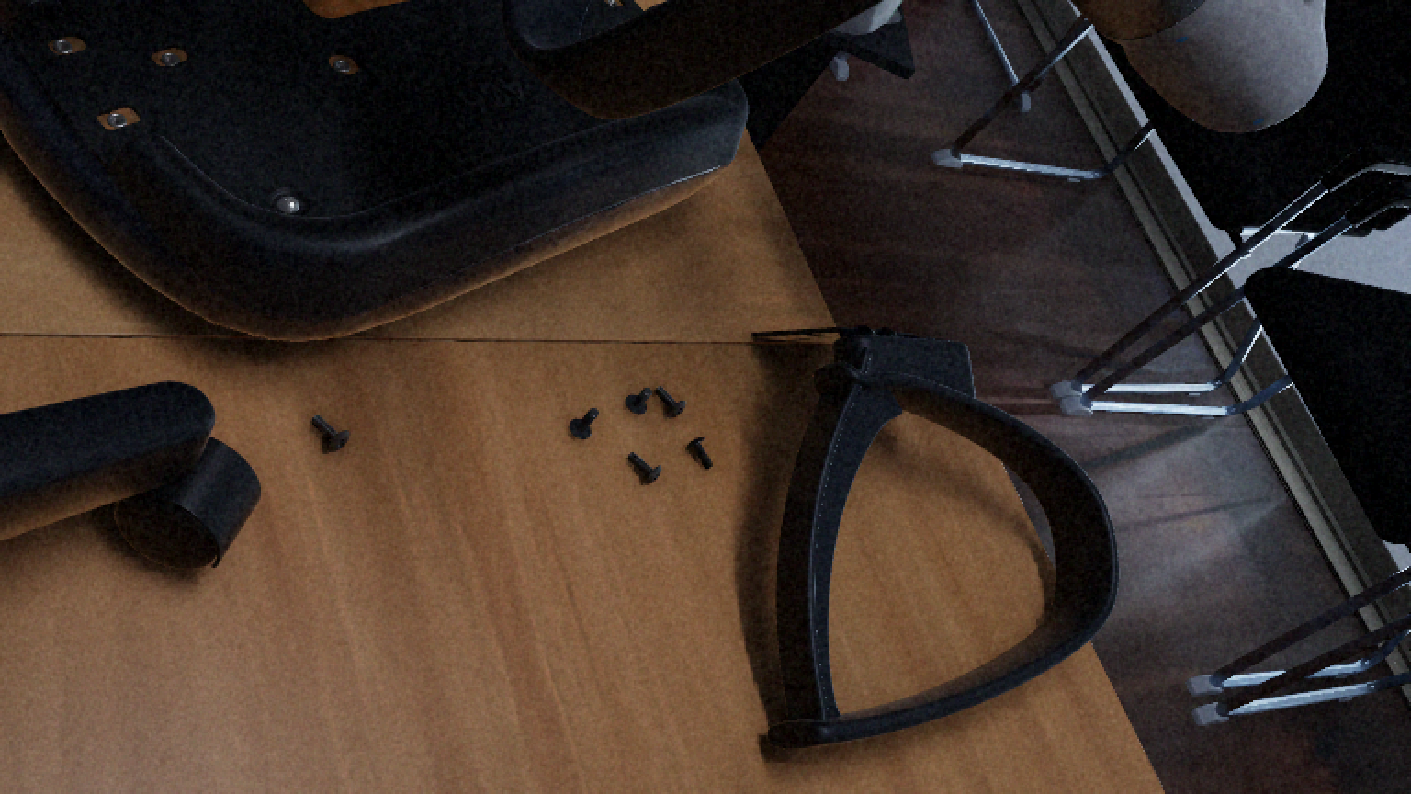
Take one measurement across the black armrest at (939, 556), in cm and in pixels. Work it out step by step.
Actual size ~ 24.4 cm
Endpoints: (930, 336), (946, 716)
Size in pixels = sqrt((946 - 930)**2 + (716 - 336)**2) = 380 px
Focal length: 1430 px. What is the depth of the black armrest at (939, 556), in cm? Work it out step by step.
Distance from the camera = focal length * actual size / size in pixels = 1430 * 24.4 / 380 = 91.8 cm
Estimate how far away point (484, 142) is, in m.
0.828
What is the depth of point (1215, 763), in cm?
218.5
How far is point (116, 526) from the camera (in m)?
0.685
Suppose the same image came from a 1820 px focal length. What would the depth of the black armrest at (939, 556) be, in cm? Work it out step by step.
Distance from the camera = focal length * actual size / size in pixels = 1820 * 24.4 / 380 = 116.9 cm
